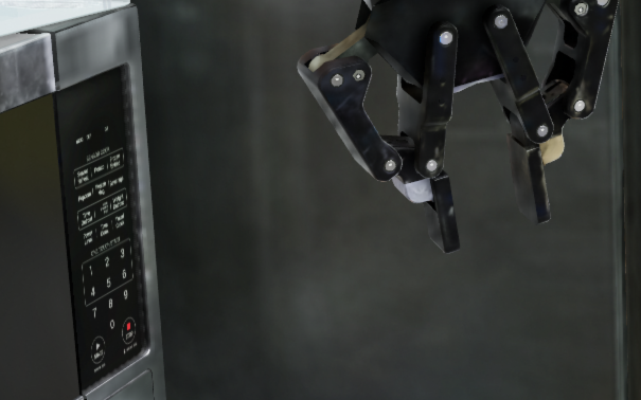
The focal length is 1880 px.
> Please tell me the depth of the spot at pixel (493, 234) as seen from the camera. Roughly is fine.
4 feet
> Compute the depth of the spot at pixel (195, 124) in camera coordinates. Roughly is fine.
4 feet
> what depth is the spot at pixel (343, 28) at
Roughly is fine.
4 feet
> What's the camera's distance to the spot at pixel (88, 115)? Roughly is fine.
4 feet
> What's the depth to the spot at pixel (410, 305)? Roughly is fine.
4 feet
